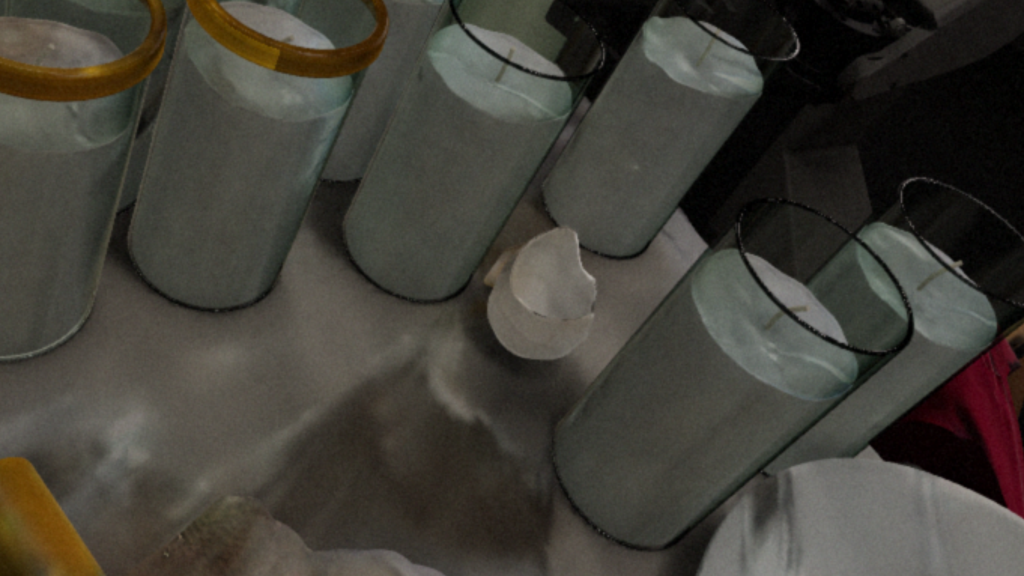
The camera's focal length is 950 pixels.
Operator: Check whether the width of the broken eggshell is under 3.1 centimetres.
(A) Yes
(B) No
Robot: (B)
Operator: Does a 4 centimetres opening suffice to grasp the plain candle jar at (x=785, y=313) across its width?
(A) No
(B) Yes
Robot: (A)
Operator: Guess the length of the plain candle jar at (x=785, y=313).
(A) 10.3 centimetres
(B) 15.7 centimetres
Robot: (B)
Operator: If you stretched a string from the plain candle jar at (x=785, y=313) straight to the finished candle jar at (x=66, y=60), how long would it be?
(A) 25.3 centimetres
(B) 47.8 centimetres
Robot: (A)
